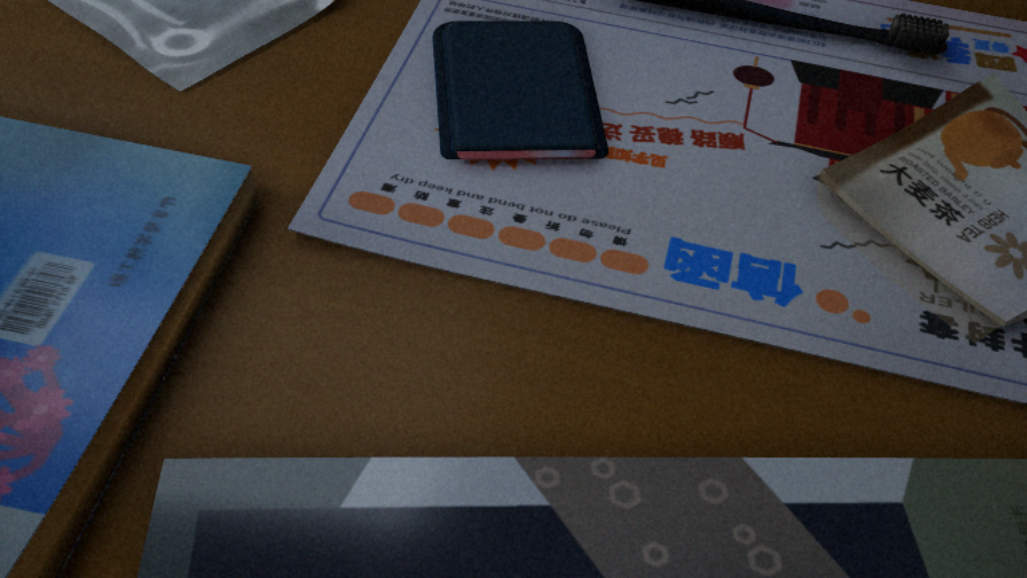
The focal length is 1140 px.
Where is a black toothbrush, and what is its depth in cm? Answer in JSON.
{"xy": [928, 30], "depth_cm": 48.5}
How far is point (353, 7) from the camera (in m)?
0.499
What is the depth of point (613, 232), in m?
0.408
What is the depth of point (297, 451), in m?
0.340
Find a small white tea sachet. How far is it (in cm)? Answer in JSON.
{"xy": [963, 222], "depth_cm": 40.8}
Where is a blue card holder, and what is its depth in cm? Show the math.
Location: (503, 117)
Endpoints: (435, 89), (595, 89)
Apparent size = 595 - 435 = 160 px
Real size ≈ 6.4 cm
Distance from the camera = focal length × real size / apparent size = 1140 × 6.4 / 160 = 45.6 cm
